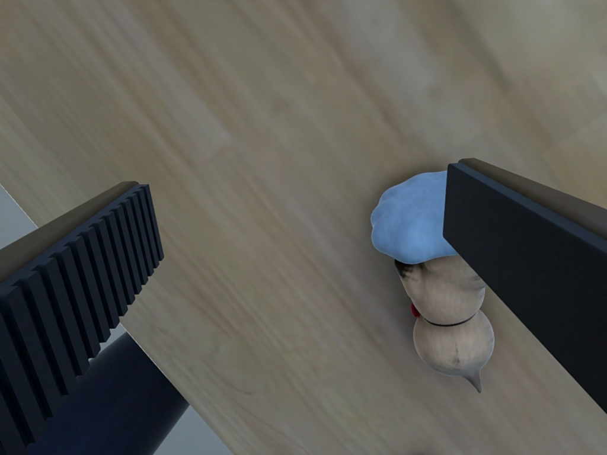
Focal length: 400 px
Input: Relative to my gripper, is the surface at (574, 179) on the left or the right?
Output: The surface at (574, 179) is positioned to the gripper's right.
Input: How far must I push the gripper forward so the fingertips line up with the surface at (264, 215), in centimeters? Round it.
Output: The forward offset of the surface at (264, 215) from the gripper's fingertips along the gripper's axis is 15 cm.
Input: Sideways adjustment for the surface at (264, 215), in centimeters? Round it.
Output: The left/right displacement of the surface at (264, 215) relative to the tool tip is 2 cm left.
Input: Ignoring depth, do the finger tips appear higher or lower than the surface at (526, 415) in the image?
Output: The finger tips are higher in the image.
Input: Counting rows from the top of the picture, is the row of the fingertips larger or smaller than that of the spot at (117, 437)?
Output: The row number is smaller for the fingertips.
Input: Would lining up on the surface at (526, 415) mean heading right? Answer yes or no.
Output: Yes
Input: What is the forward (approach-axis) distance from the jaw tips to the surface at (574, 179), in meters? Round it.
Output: The axial distance from the jaws to the surface at (574, 179) is 0.10 m.
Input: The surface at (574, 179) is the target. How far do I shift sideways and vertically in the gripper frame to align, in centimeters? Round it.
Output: The alignment correction needed for the surface at (574, 179) in the tool frame is 15 cm right and 2 cm down.
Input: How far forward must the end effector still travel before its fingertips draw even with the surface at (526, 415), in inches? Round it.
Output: The approach-axis offset between the TCP and the surface at (526, 415) is 3 in.
